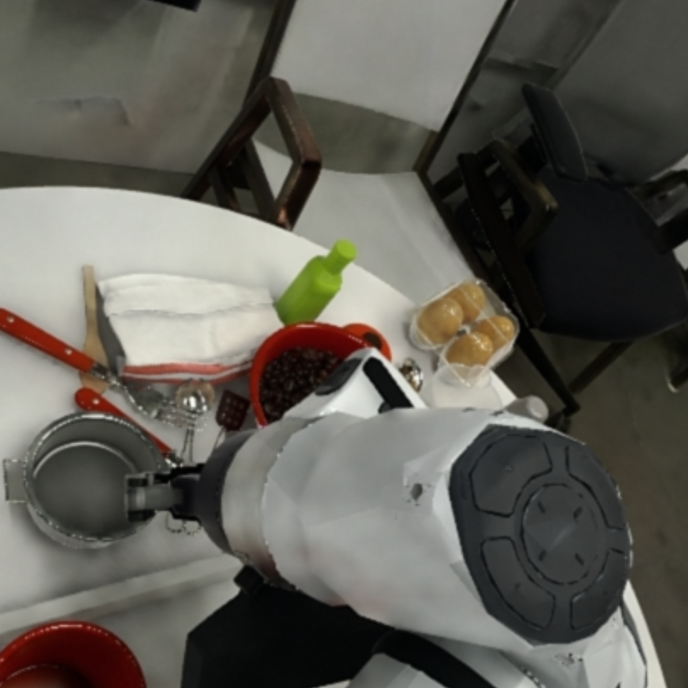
(1) Is the point at 433,266 or the dish towel at 154,343 the nearer one?
Solution: the dish towel at 154,343
(2) Where along the depth axis is the low steel pot at 70,501, counting from the camera?
Solution: 0.53 m
(3) Depth to the red bowl at 278,344, please.
Solution: 0.64 m
(4) How far back from the lens is the green bottle at 297,305?
Solution: 0.68 m
(5) Could you tell me how far apart the low steel pot at 70,501 and the dish towel at 154,343 really are?
Solution: 0.14 m
(6) Please tell me the depth of the point at 138,130 as seen from the camera.
Solution: 1.54 m
(7) Relative to the camera, is the point at 223,252 nearer than the point at 355,58? Answer yes or no.
Solution: yes
